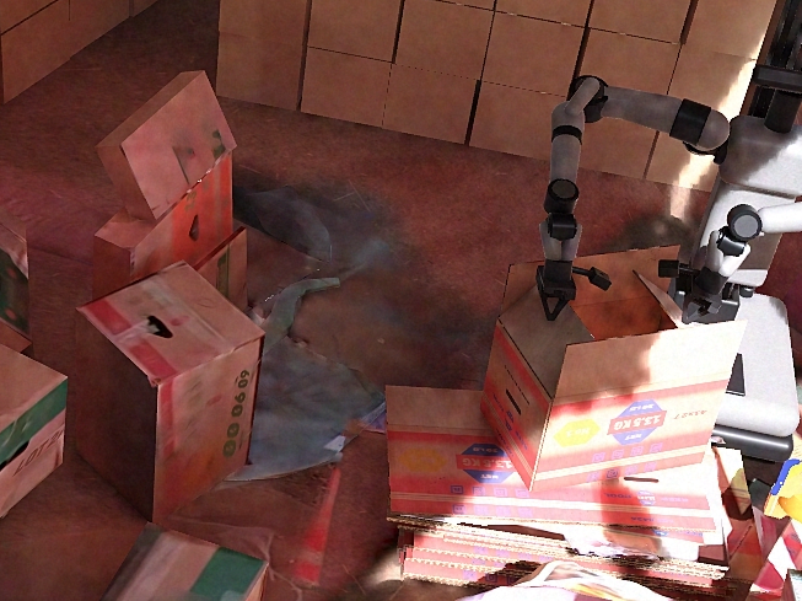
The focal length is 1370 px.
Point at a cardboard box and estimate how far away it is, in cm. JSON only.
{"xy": [147, 176], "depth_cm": 299.9}
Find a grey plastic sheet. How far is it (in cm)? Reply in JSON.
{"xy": [308, 384], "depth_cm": 336.6}
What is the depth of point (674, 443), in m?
2.937
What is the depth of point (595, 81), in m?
2.904
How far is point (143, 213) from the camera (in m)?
3.033
